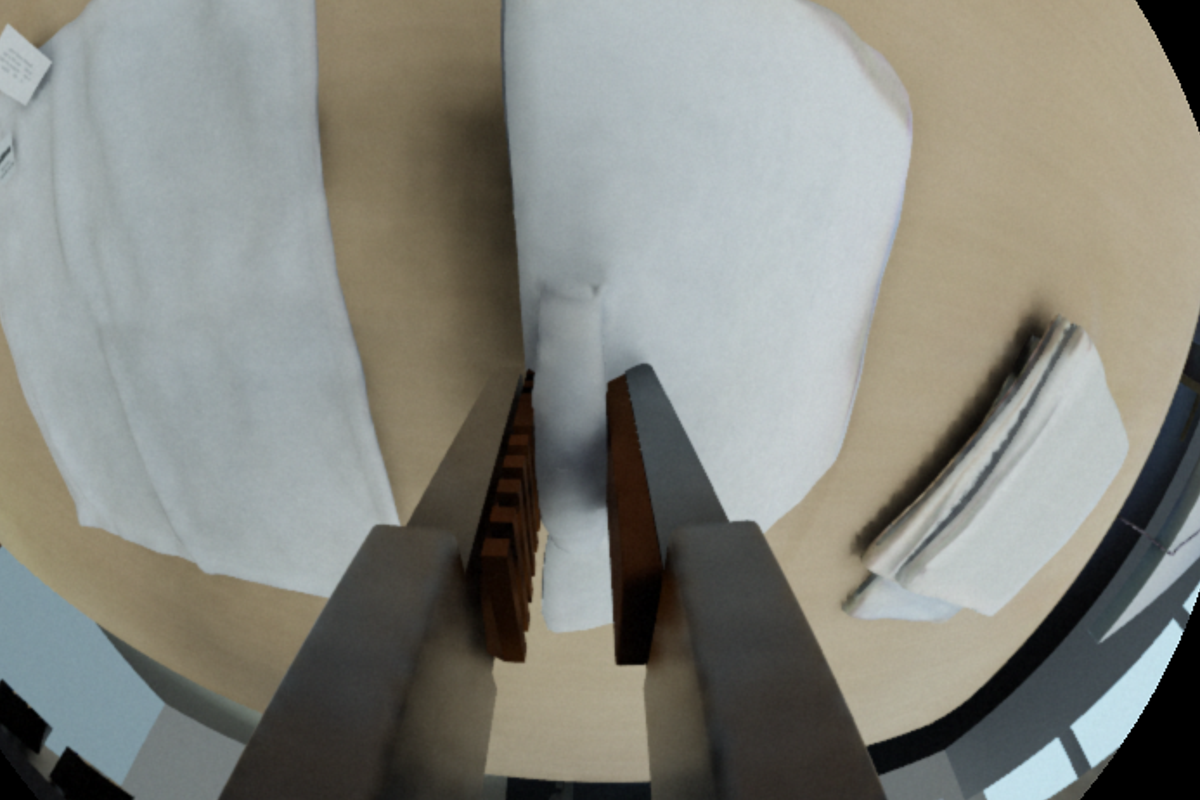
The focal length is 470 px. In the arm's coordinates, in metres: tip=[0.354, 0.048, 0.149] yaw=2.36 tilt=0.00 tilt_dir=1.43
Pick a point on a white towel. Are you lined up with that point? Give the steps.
White towel: at (137, 317)
Spot straight below the gripper: (576, 291)
Offset right in the image ≈ -0.187 m
Offset up in the image ≈ 0.003 m
Image right, in the arm's axes = (cos(yaw), sin(yaw)) = (cos(2.36), sin(2.36)) = (-0.710, 0.704)
Image up, in the arm's axes = (-sin(yaw), cos(yaw)) = (-0.704, -0.710)
Move = offset right × image right + offset up × image up = -0.187 × (-0.710, 0.704) + 0.003 × (-0.704, -0.710) = (0.131, -0.134) m
New position = tip + move = (0.354, 0.048) + (0.131, -0.134) = (0.485, -0.086) m
Distance to move = √(0.131² + (-0.134)²) = 0.187 m
Lined up (within 0.02 m)? 0.187 ≥ 0.02, so no
